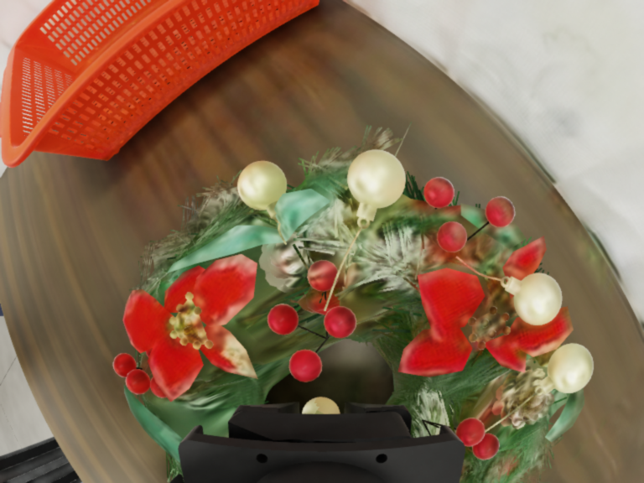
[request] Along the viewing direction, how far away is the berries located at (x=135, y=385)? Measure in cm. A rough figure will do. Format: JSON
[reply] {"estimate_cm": 13}
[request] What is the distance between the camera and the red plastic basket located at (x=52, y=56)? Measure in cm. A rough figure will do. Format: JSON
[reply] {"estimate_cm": 23}
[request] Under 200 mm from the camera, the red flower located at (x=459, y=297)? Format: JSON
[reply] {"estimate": true}
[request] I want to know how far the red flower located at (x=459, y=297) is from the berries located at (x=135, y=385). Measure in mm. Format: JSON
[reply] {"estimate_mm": 164}
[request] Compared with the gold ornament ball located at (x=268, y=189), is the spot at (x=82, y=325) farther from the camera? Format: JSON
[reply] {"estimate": true}
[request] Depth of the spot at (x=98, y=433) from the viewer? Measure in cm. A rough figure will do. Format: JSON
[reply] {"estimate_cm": 22}
